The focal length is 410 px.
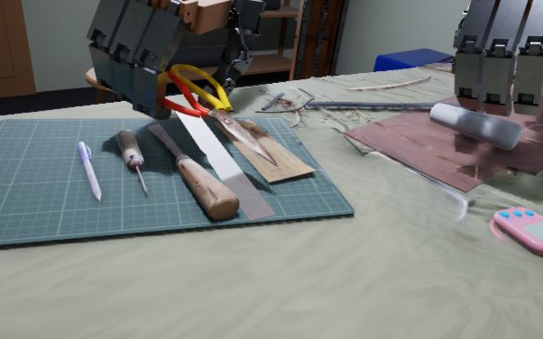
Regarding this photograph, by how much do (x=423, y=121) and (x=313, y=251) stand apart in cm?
51.1

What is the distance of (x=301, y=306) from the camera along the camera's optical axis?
14.94 inches

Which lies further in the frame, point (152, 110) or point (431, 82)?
point (431, 82)

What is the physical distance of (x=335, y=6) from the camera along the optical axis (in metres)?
1.26

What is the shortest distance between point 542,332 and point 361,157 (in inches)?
13.45

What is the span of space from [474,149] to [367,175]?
267 mm

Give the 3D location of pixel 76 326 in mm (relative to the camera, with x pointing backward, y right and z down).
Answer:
(-333, -158, 127)

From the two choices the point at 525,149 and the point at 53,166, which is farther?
the point at 525,149

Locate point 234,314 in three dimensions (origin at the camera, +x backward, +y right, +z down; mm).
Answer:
(-363, -33, 127)

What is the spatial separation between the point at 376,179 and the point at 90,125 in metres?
0.44

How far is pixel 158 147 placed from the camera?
601 mm

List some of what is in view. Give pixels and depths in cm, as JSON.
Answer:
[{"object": "awl", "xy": [133, 161], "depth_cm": 52.7}, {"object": "scissors", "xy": [232, 123], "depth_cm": 53.1}, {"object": "long black strip", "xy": [317, 104], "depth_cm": 83.1}, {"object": "translucent plastic ruler", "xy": [247, 196], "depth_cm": 51.4}]

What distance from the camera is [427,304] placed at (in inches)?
15.81

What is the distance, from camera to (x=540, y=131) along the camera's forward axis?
876 millimetres

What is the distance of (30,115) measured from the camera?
65.4 cm

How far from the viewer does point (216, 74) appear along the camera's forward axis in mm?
602

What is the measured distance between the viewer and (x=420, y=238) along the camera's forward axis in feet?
1.61

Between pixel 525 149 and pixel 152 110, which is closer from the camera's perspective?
pixel 152 110
